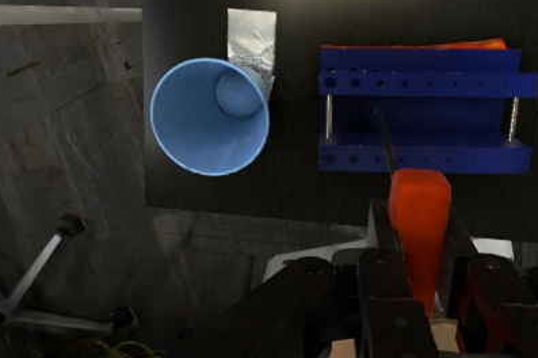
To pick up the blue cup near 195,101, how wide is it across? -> 3.6 in
